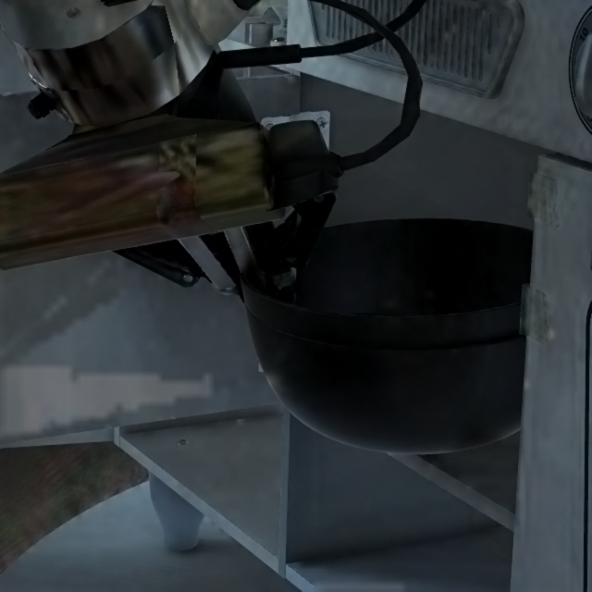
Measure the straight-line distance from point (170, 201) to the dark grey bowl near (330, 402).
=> Approximately 15.0 cm
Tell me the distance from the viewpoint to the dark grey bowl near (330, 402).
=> Approximately 91.3 cm
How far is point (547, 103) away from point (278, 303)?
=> Approximately 16.1 cm
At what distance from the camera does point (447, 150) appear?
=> Approximately 110.8 cm
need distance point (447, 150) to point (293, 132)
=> Approximately 31.0 cm
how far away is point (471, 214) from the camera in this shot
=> Approximately 112.6 cm
